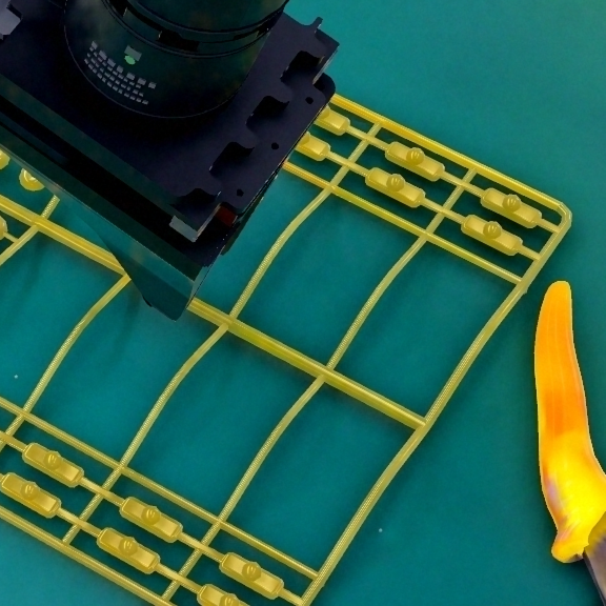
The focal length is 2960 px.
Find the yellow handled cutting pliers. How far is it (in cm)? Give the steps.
Position in the image: (565, 502)
Edge pixels: (538, 448), (591, 442)
Size in the image = sqrt((591 - 538)^2 + (448 - 442)^2) = 53 px
Actual size ≈ 1.7 cm
Distance from the camera = focal length * actual size / size in the image = 2960 * 1.7 / 53 = 94.9 cm
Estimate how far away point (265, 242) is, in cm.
98.6
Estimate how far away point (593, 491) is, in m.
0.913
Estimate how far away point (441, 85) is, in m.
1.021
